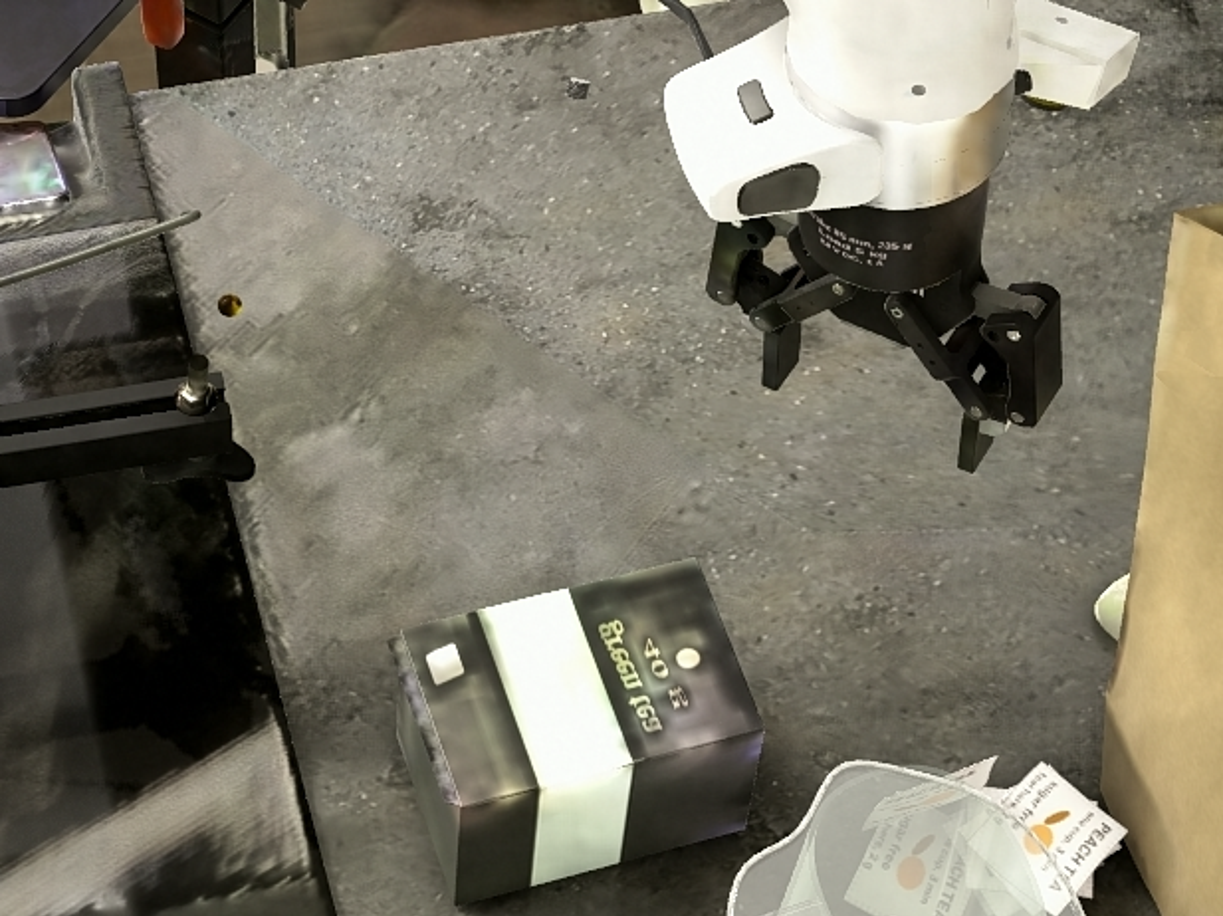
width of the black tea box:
0.15 m
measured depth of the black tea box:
1.45 m
